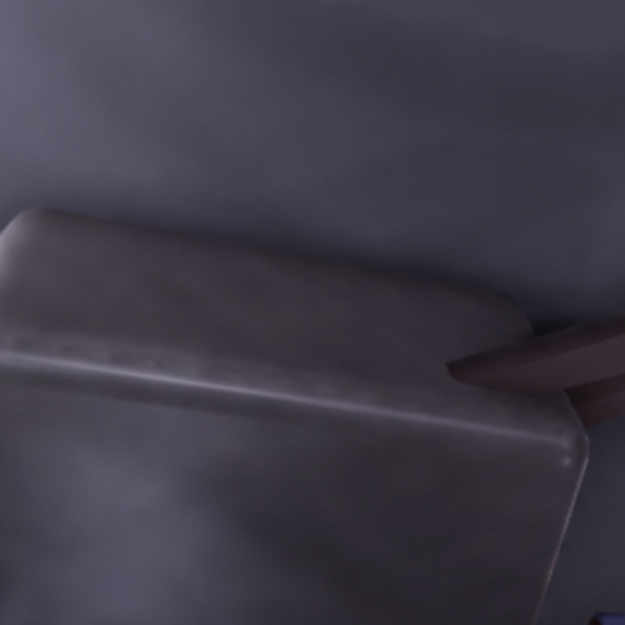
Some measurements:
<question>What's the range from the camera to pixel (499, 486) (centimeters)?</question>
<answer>I'd estimate 7.0 cm.</answer>
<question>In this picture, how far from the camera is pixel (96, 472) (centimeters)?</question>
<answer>Depth: 6.7 cm.</answer>
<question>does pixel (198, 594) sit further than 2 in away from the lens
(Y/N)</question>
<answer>Y</answer>
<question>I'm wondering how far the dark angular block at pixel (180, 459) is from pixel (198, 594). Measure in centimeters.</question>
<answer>Approximately 1.8 cm.</answer>
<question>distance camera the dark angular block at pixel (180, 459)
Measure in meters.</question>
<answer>Roughly 0.067 m.</answer>
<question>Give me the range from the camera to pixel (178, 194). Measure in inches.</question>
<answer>About 3.2 in from the camera.</answer>
